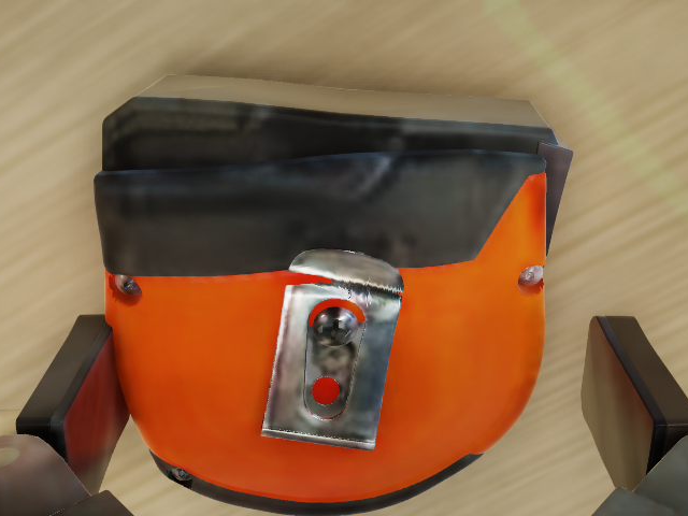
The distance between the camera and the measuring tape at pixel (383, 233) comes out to 15 centimetres.
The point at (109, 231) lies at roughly 15 centimetres from the camera.
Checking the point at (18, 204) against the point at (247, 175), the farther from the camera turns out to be the point at (18, 204).
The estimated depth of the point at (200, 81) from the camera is 17 centimetres.
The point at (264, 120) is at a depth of 15 centimetres.
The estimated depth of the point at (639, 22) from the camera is 18 centimetres.
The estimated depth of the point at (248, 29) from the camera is 18 centimetres.
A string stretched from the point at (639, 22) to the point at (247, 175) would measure 9 centimetres.
